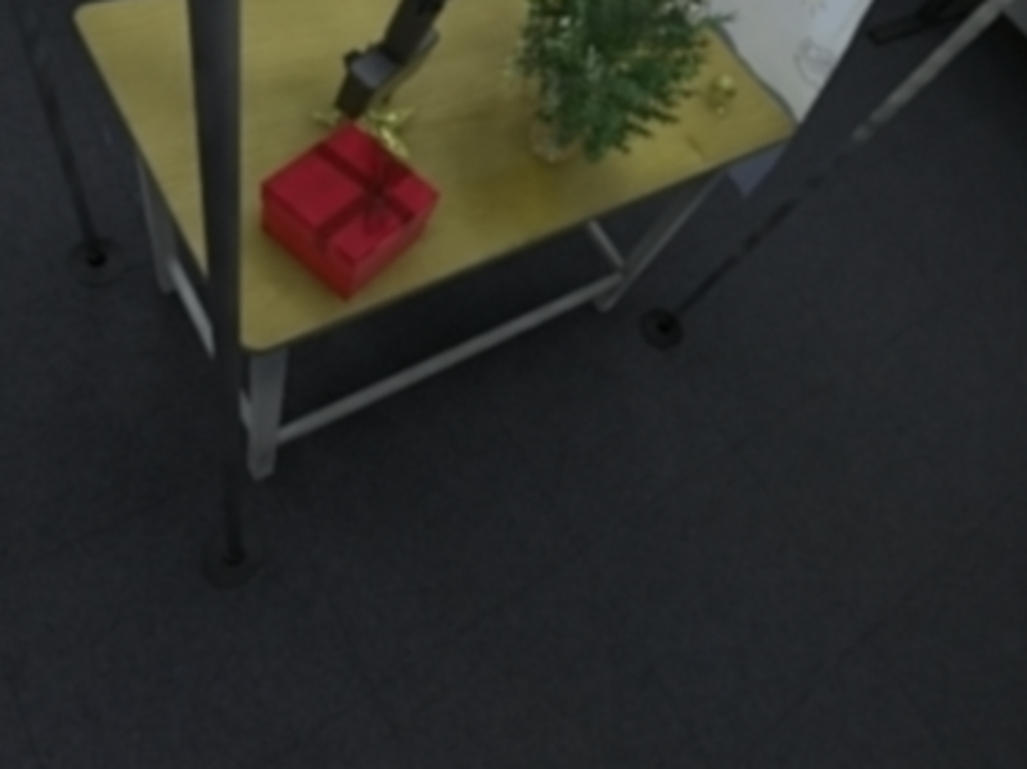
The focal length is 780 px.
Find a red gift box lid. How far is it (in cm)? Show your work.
Location: (370, 204)
Endpoints: (301, 153), (399, 238)
Apparent size = sqrt((399 - 301)^2 + (238 - 153)^2) = 130 px
True size: about 15.8 cm
Depth = focal length * true size / apparent size = 780 * 15.8 / 130 = 94.8 cm
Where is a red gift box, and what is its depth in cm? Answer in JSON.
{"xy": [326, 271], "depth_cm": 95.1}
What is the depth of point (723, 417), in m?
1.947
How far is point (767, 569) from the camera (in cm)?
178.1
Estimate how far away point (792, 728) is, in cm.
162.1
